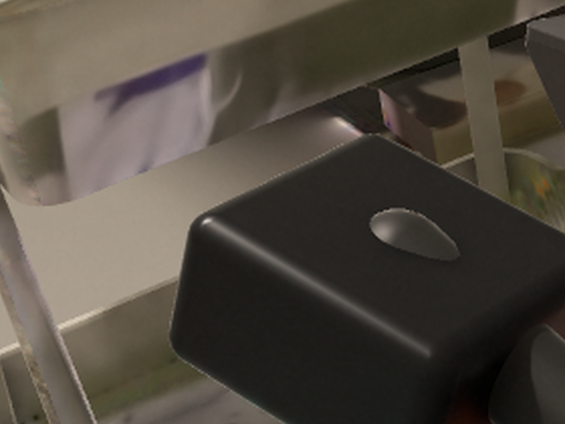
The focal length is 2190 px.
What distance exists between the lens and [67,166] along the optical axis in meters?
0.883

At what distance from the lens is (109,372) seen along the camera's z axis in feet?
3.962

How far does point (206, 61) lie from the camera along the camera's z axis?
2.932 feet

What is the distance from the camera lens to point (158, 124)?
896 millimetres

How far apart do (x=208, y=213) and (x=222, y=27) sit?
0.617 m

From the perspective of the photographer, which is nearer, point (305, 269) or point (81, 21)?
point (305, 269)

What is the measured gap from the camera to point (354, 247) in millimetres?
277

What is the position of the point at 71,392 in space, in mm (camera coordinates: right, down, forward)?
(-91, 78, 944)

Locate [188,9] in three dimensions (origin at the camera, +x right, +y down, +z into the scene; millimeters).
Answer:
(-38, -81, 879)

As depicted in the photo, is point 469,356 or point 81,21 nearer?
point 469,356

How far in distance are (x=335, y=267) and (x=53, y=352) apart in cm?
67.5

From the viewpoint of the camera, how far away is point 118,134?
34.97 inches

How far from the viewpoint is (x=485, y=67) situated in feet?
4.067

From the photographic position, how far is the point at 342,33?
3.021 ft

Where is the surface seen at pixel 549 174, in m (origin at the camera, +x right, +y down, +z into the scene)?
(0.153, -0.021, 1.253)

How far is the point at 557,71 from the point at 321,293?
348 mm

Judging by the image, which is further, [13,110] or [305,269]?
[13,110]

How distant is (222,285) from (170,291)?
0.938 m

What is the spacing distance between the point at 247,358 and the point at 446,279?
2.7cm

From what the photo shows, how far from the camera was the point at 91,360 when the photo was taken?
47.27 inches
